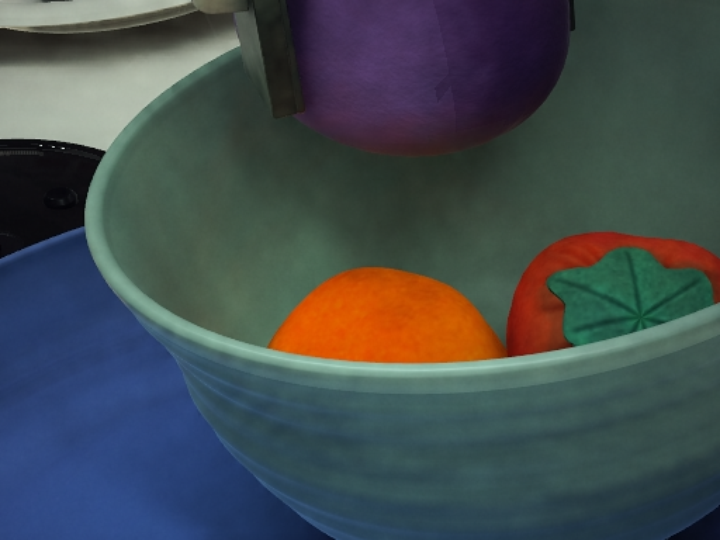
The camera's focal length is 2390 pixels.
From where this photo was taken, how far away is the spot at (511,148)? 0.57 metres
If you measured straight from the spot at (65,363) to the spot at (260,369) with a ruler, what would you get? 0.17 metres
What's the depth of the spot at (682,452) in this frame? 0.45 metres
